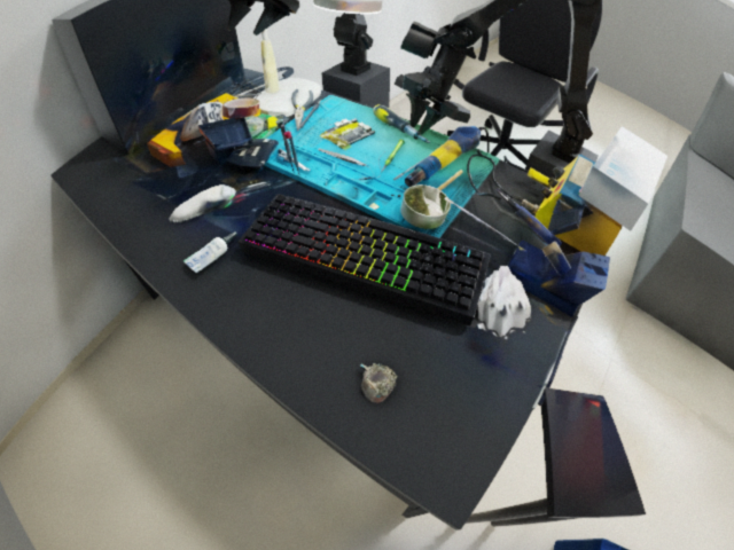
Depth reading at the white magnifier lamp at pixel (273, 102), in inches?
35.9 in
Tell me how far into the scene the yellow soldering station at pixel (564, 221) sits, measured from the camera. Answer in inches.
22.4 in
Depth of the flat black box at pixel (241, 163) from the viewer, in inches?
29.8 in
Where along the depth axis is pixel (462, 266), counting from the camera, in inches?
22.8 in
